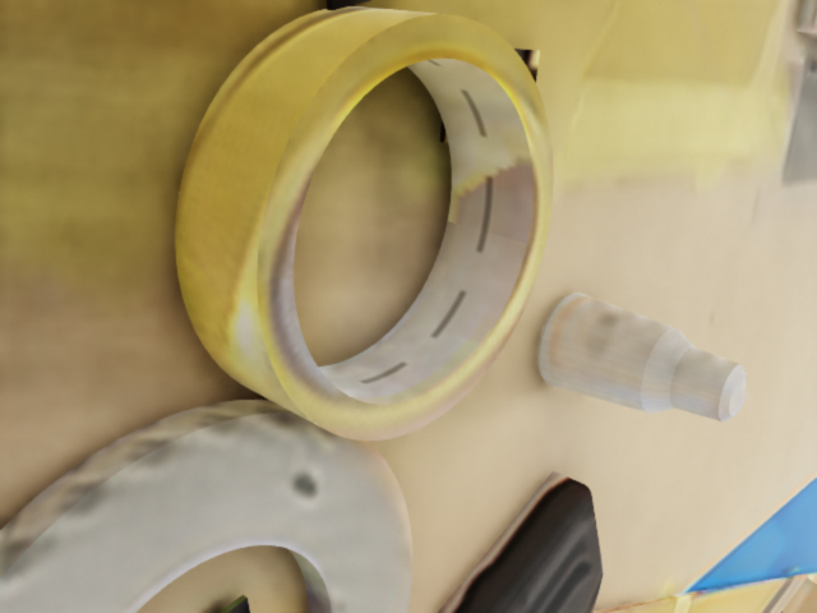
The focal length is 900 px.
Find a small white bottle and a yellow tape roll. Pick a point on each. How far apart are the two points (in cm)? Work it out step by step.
Small white bottle: at (573, 349), depth ≈ 27.8 cm
Yellow tape roll: at (268, 185), depth ≈ 15.3 cm
Difference in the image plane ≈ 8.3 cm
Depth difference = 27.8 − 15.3 = 12.5 cm
Straight-line distance = √(difference in the image plane² + depth difference²) = √(8.3² + 12.5²) = 15.0 cm
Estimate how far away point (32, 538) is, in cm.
15.6
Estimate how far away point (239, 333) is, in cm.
16.7
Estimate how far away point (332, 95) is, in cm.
15.8
